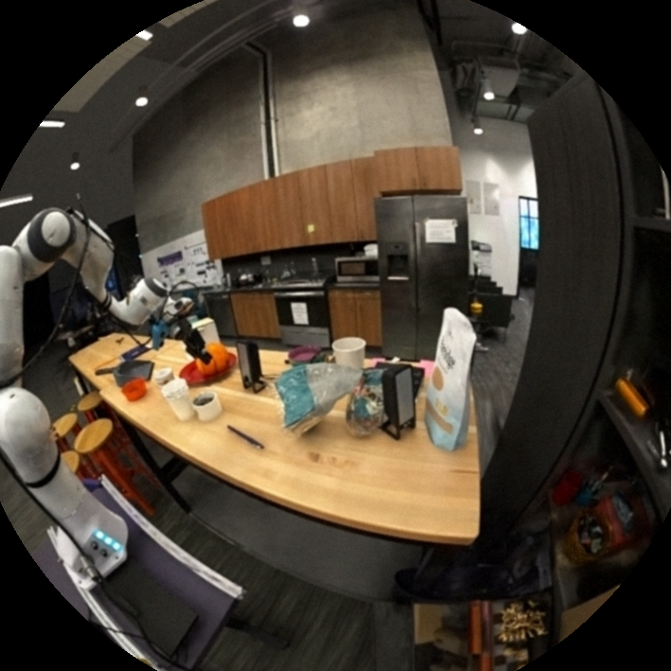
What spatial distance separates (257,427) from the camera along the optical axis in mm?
619

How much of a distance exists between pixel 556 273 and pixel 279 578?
1.758 meters

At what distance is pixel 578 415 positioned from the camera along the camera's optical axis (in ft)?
1.368

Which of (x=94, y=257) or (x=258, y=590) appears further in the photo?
(x=258, y=590)

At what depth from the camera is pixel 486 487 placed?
0.952 m

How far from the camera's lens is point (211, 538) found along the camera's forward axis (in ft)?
3.485

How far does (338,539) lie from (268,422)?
102.4cm

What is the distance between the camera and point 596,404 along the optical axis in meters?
0.360

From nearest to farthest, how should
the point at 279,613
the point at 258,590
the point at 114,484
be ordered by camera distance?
the point at 279,613, the point at 258,590, the point at 114,484

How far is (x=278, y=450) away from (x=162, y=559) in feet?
1.320

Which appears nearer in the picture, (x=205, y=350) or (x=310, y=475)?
(x=310, y=475)

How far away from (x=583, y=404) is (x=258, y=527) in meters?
1.649

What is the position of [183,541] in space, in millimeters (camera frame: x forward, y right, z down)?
(1005, -949, 1258)

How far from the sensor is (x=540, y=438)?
1.946ft

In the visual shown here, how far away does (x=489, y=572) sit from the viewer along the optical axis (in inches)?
17.84

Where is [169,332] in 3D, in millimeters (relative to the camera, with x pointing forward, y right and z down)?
(682, -516, -14)

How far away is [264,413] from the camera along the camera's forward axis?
2.215 ft
